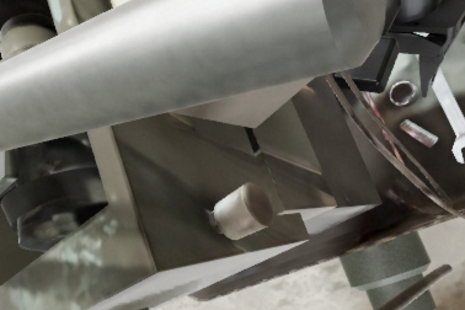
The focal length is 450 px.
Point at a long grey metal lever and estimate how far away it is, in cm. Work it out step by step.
Location: (140, 73)
Edges: (107, 11), (133, 120)
Apparent span = √((133 − 107)² + (120 − 11)²) = 112 px
Actual span ≈ 1.5 cm
Distance = focal length × actual span ÷ apparent span = 450 × 1.5 ÷ 112 = 6.0 cm
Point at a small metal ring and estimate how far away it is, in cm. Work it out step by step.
Location: (400, 94)
Edges: (394, 84), (413, 103)
Apparent span = √((413 − 394)² + (103 − 84)²) = 27 px
Actual span ≈ 3.0 cm
Distance = focal length × actual span ÷ apparent span = 450 × 3.0 ÷ 27 = 50.0 cm
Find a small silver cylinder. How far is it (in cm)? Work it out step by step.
Location: (422, 133)
Edges: (402, 121), (435, 143)
Apparent span = √((435 − 402)² + (143 − 121)²) = 40 px
Actual span ≈ 4.4 cm
Distance = focal length × actual span ÷ apparent span = 450 × 4.4 ÷ 40 = 49.5 cm
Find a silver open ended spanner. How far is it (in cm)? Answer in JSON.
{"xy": [450, 103], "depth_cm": 48.9}
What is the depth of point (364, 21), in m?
0.04
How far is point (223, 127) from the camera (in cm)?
30.1
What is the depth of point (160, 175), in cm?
23.3
